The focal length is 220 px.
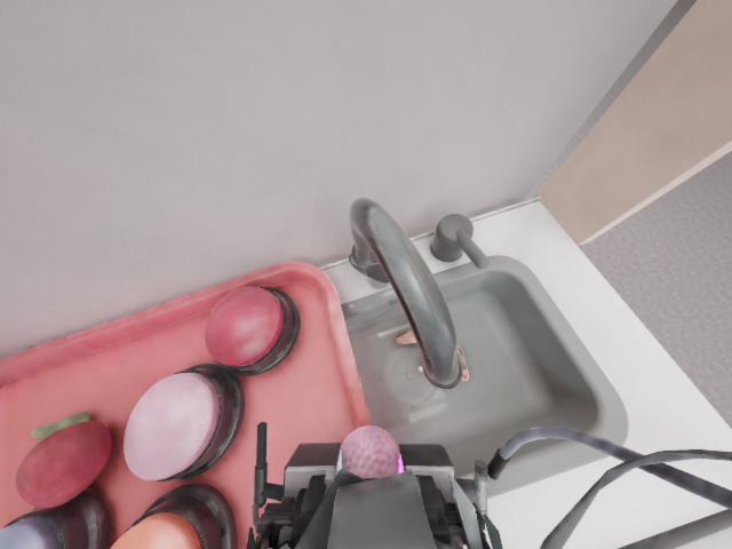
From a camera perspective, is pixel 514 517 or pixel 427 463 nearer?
pixel 427 463

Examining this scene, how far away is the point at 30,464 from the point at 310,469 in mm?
230

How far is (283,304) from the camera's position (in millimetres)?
211

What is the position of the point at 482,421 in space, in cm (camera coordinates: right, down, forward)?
(12.4, 15.7, 23.3)

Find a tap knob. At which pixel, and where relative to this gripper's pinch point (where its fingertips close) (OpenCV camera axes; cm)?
(452, 248), offset (8.5, -14.5, 7.4)

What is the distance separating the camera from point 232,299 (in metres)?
0.206

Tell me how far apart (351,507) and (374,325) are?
8.38 inches

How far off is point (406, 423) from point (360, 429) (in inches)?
5.23

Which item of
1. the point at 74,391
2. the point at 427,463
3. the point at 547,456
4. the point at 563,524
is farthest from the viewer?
the point at 74,391

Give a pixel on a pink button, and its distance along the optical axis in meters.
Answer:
(188, 427), 0.167 meters

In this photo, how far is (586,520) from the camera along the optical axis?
6.14 inches

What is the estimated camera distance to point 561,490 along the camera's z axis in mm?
164

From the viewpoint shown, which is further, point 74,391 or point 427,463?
point 74,391

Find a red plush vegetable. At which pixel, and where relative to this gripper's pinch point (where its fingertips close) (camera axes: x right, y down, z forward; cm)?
(44,479), offset (-23.7, 3.0, 1.4)

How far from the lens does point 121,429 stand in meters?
0.207

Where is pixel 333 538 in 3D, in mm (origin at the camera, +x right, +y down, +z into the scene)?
(-9, 71, 58)

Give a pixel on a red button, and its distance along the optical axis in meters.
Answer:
(268, 332), 0.192 meters

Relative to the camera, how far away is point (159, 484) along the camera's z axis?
0.613 ft

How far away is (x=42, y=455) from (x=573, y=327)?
450 mm

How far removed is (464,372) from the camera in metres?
0.231

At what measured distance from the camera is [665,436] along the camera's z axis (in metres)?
0.169
